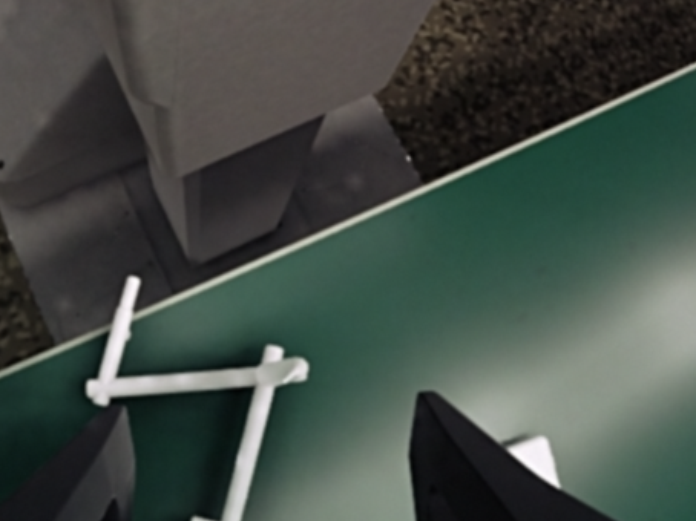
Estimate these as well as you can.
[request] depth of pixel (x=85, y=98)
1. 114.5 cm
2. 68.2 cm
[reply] 2. 68.2 cm
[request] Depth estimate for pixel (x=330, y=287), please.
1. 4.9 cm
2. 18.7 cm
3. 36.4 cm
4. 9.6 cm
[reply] 2. 18.7 cm
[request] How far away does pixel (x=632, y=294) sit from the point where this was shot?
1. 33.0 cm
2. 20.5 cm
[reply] 2. 20.5 cm
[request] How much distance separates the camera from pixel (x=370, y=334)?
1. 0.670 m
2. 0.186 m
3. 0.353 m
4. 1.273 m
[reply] 2. 0.186 m
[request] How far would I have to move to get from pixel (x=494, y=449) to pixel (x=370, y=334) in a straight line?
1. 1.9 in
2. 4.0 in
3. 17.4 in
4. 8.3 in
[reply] 2. 4.0 in
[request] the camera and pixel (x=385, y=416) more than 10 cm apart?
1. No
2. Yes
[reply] 2. Yes
